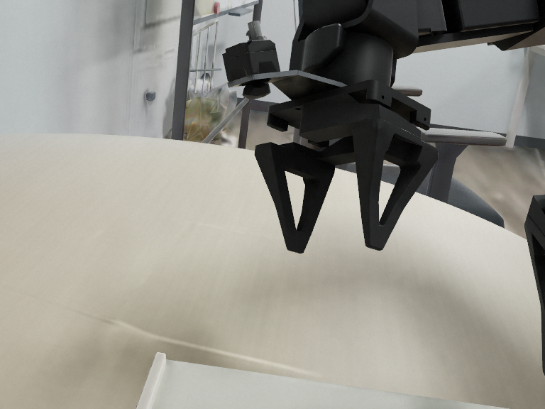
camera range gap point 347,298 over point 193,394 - 307 millimetres
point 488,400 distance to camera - 569 millimetres
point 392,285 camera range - 747 millimetres
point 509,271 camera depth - 831 millimetres
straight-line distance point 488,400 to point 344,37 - 308 millimetres
